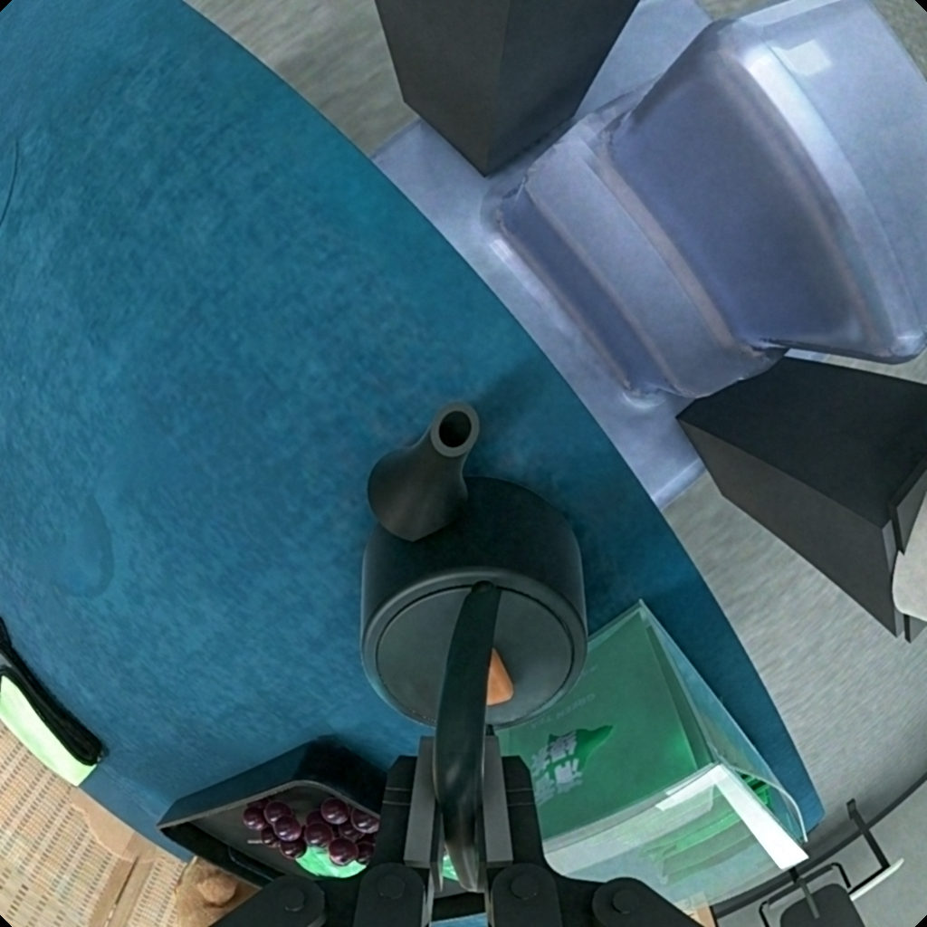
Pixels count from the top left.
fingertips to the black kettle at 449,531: 0.075 m
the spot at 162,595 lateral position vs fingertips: 0.162 m left
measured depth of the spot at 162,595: 0.196 m
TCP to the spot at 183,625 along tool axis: 0.100 m
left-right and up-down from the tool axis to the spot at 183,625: 0.153 m left, then 0.041 m down
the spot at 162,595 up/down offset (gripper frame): 0.022 m down
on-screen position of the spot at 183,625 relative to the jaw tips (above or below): above
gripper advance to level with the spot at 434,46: 0.240 m
